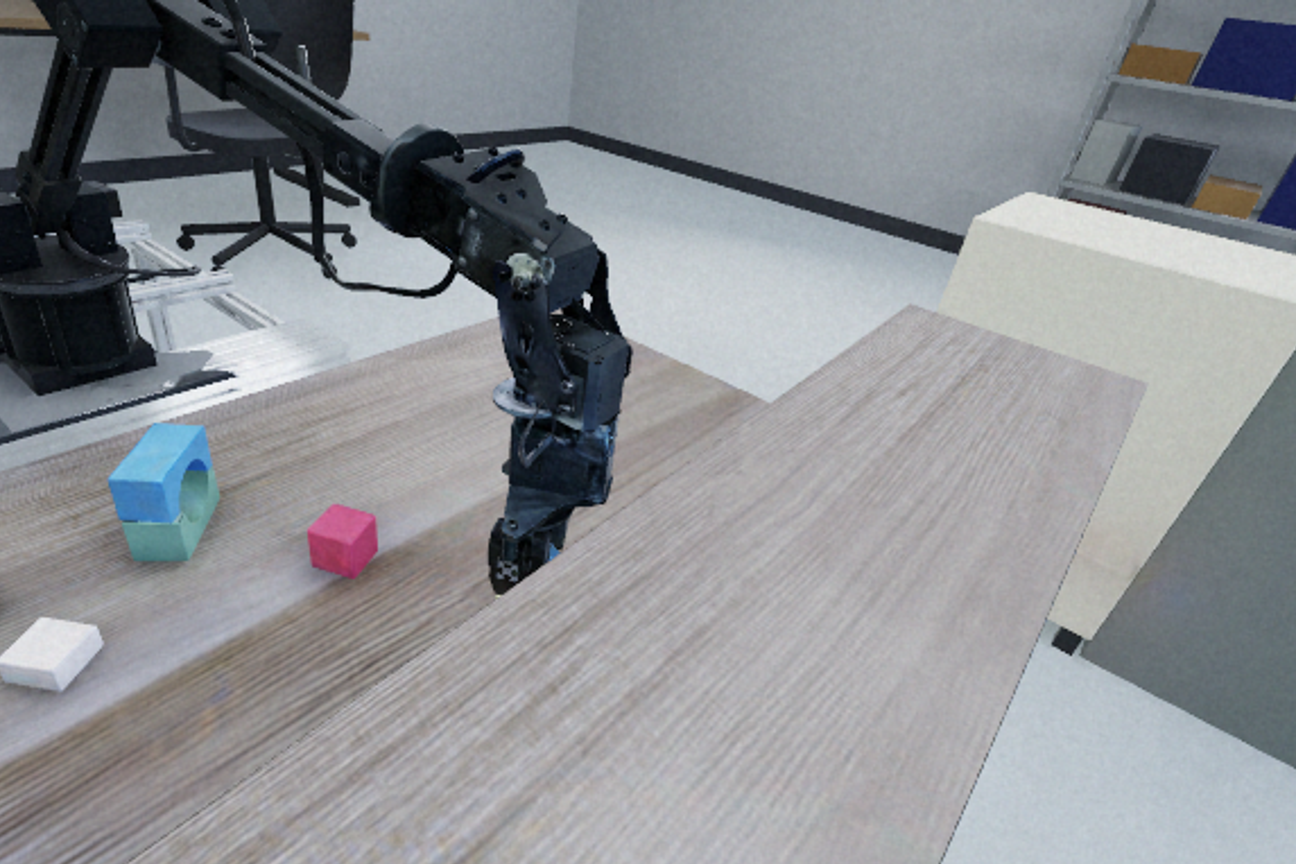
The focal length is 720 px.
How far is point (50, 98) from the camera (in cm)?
43.9
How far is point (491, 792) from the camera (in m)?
0.193
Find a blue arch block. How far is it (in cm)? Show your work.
Position in the image: (175, 453)
Edge pixels: (127, 520), (192, 425)
Size in pixels = √((192 − 127)² + (520 − 425)²) = 115 px
True size ≈ 6.6 cm
Distance = focal length × true size ÷ size in pixels = 720 × 6.6 ÷ 115 = 41.3 cm
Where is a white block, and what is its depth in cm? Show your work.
Position in the image: (37, 648)
Edge pixels: (27, 631), (74, 678)
Size in pixels = √((74 − 27)² + (678 − 631)²) = 66 px
True size ≈ 3.4 cm
Distance = focal length × true size ÷ size in pixels = 720 × 3.4 ÷ 66 = 37.1 cm
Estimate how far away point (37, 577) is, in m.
0.407
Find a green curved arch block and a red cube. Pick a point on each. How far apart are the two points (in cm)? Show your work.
Green curved arch block: pixel (191, 507), depth ≈ 45.2 cm
Red cube: pixel (329, 534), depth ≈ 42.0 cm
Difference in the image plane ≈ 9.9 cm
Depth difference = 45.2 − 42.0 = 3.2 cm
Straight-line distance = √(difference in the image plane² + depth difference²) = √(9.9² + 3.2²) = 10.4 cm
